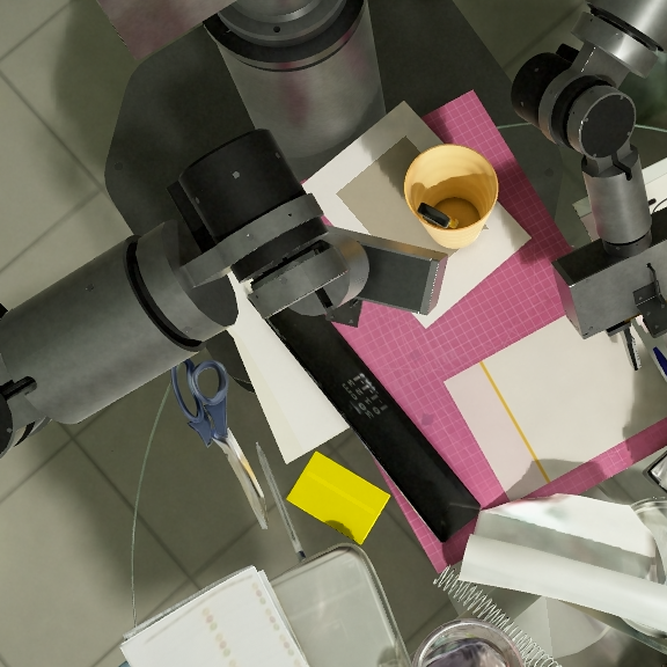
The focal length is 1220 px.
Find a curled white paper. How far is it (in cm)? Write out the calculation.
Position in the image: (552, 543)
Edge pixels: (476, 525), (664, 573)
Apparent span = sqrt((664 - 476)^2 + (573 - 525)^2) = 194 px
True span ≈ 20.1 cm
Depth = focal length * true span / apparent span = 1220 * 20.1 / 194 = 126.4 cm
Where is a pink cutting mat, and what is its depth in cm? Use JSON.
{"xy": [387, 345], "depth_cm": 132.6}
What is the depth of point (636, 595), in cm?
120.3
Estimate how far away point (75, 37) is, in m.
2.202
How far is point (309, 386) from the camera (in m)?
1.318
